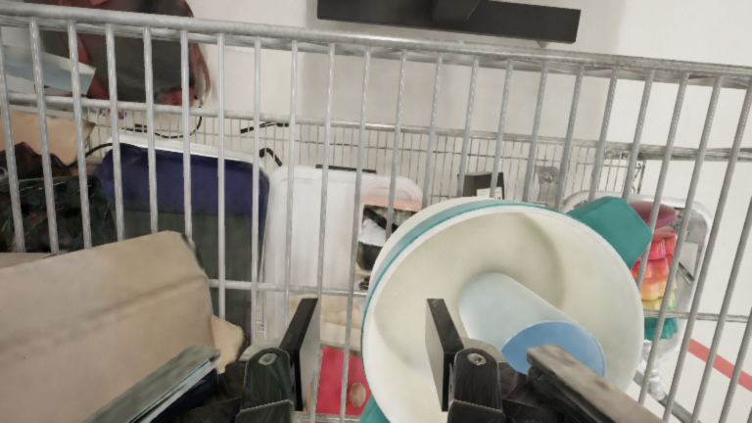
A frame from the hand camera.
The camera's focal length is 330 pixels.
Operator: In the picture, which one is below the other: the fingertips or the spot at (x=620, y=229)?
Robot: The fingertips.
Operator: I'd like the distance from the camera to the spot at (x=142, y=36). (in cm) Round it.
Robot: 20cm.
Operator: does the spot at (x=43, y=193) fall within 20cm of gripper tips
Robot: Nope.
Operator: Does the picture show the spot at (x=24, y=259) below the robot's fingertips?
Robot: Nope.
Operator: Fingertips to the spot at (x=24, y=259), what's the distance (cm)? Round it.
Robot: 20cm.
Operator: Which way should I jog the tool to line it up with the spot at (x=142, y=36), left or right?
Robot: Left.
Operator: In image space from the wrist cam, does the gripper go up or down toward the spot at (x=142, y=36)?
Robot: Up.
